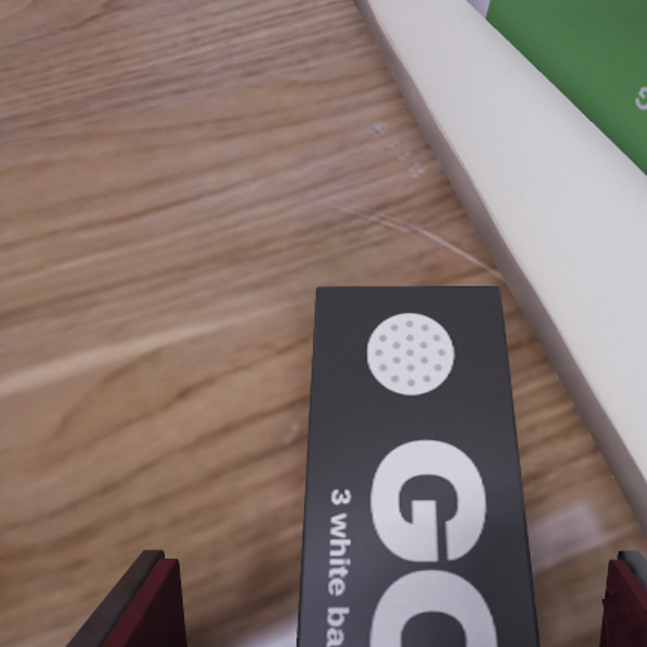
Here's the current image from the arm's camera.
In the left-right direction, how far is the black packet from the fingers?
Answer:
Right by 12 millimetres.
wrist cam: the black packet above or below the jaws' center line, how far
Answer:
Up by 12 millimetres.
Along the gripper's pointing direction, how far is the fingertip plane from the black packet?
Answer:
6 millimetres.
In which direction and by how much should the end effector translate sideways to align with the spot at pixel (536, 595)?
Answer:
Right by 36 millimetres.
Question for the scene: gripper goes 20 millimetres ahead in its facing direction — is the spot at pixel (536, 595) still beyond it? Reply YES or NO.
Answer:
YES.
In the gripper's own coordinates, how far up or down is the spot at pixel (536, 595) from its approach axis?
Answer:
Down by 23 millimetres.
